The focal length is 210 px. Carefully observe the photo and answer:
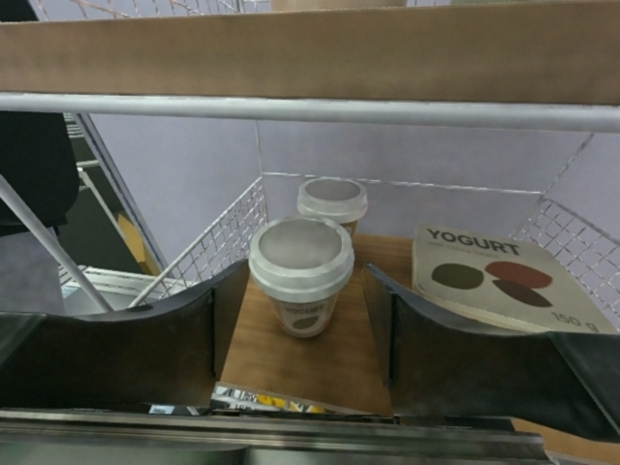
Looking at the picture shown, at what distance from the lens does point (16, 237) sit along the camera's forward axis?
0.11 m

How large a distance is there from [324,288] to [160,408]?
0.39 m

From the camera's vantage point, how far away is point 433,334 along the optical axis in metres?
0.07

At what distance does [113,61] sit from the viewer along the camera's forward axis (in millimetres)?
35

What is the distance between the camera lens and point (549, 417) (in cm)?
3.5

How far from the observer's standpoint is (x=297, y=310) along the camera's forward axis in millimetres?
128

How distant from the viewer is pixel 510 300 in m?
0.13

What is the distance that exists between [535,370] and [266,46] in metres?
0.07

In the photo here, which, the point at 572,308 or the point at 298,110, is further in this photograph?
the point at 572,308

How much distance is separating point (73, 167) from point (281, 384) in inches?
7.41

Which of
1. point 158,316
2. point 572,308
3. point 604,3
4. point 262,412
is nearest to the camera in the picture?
point 604,3

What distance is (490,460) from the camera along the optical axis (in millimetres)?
28

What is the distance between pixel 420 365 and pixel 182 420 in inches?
3.00

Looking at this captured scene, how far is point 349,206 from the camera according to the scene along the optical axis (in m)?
0.17

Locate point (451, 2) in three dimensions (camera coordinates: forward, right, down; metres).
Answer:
(0.079, 0.054, -0.087)

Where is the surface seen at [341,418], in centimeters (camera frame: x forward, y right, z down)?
(9.0, 1.4, 8.0)

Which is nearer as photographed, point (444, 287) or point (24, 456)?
point (24, 456)

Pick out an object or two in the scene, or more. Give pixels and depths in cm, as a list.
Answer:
- white wire shelf rack (333, 48): 2.9 cm
